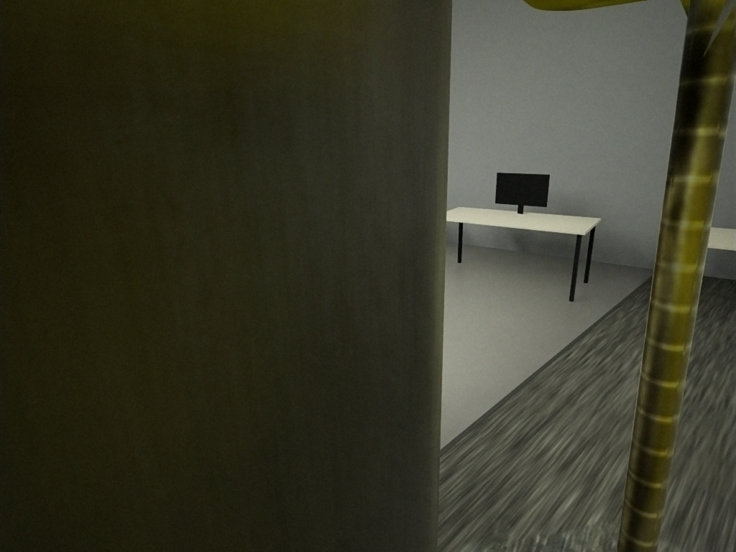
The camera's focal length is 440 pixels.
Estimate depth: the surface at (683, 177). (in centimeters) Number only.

24.7

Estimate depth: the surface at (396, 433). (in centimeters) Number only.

35.9

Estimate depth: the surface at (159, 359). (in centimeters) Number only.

18.0

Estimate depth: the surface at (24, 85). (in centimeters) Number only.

13.0

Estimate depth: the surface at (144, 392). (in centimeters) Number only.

17.7

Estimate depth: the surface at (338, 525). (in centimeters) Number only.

31.1

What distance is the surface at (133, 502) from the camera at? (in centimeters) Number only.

18.1

